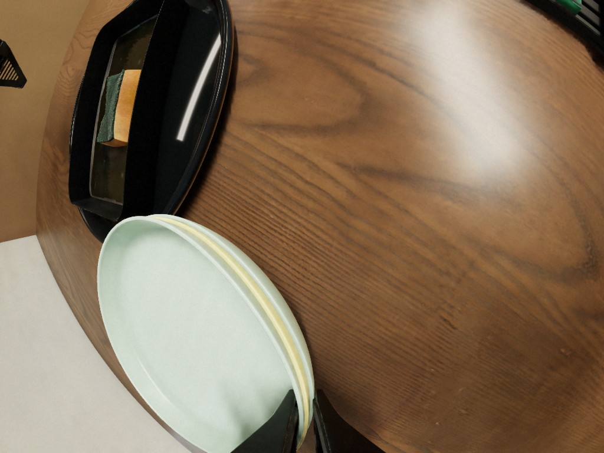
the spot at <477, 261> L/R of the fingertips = right
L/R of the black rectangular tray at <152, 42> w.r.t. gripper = left
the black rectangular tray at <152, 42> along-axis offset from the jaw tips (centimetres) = 10
